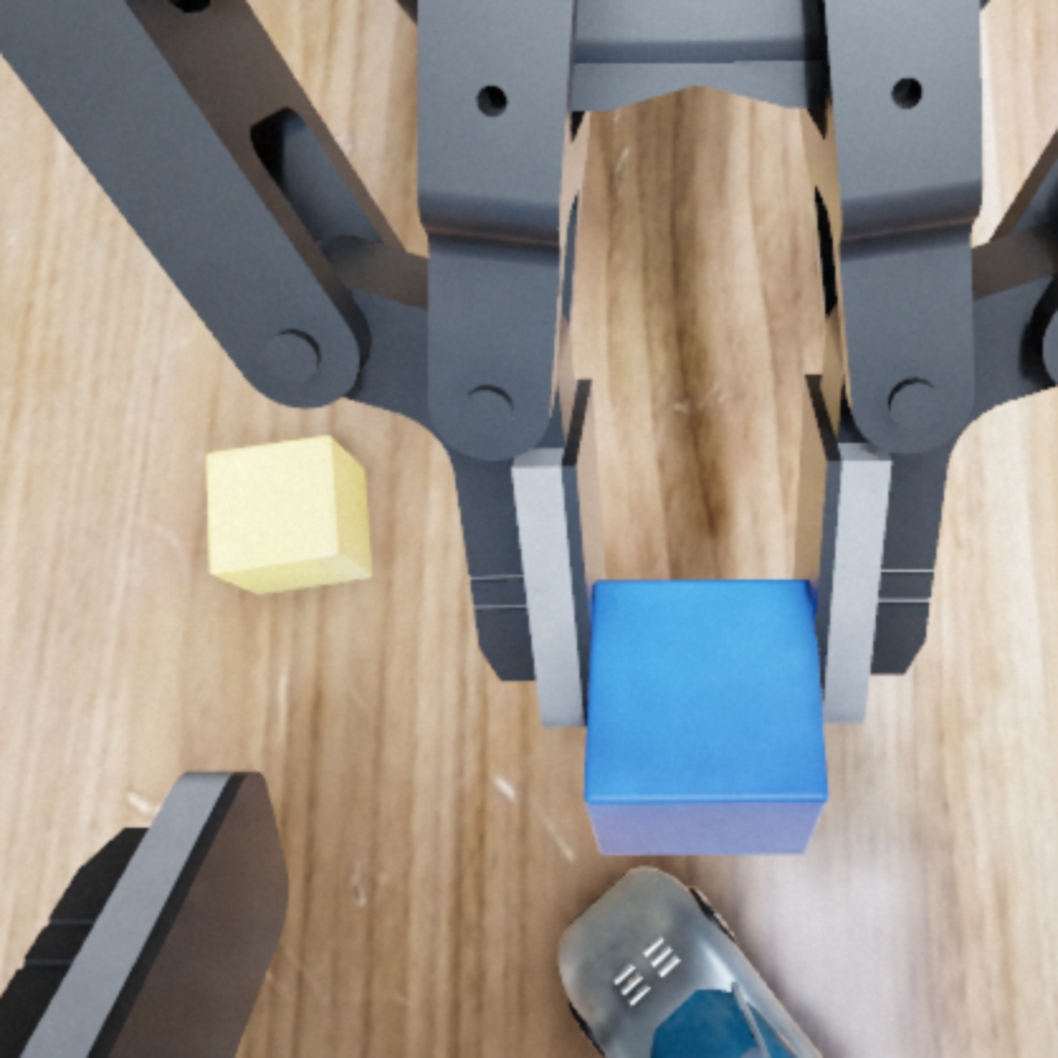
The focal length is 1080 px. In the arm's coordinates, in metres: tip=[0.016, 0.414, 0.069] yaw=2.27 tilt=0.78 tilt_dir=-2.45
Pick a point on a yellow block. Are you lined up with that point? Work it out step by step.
Yellow block: pixel (261, 547)
Spot straight below the gripper: (678, 786)
Error right in the image ≈ -0.084 m
Error up in the image ≈ 0.046 m
Image right, in the arm's axes = (cos(yaw), sin(yaw)) = (cos(2.27), sin(2.27)) = (-0.644, 0.765)
Image up, in the arm's axes = (-sin(yaw), cos(yaw)) = (-0.765, -0.644)
Move = error right * image right + error up * image up = -0.084 * (-0.644, 0.765) + 0.046 * (-0.765, -0.644) = (0.019, -0.094) m
New position = tip + move = (0.016, 0.414) + (0.019, -0.094) = (0.035, 0.320) m
Length of the move = sqrt(0.019^2 + (-0.094)^2) = 0.096 m
Lined up (within 0.02 m)? 0.096 >= 0.02, so no
